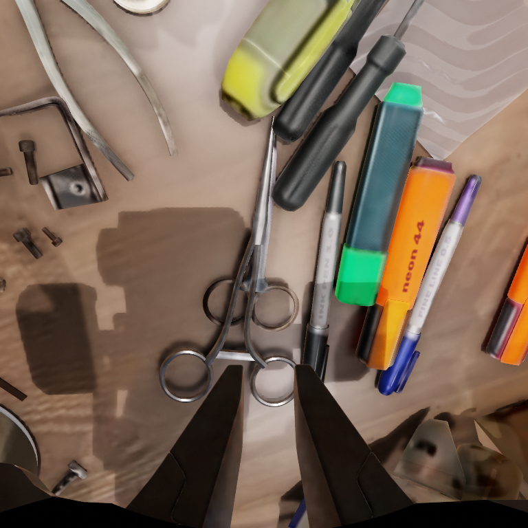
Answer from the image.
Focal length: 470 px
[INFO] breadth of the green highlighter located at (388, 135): 0.9 inches
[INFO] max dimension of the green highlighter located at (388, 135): 4.6 inches
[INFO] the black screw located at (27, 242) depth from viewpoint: 9.4 inches
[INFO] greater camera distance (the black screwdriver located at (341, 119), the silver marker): The silver marker
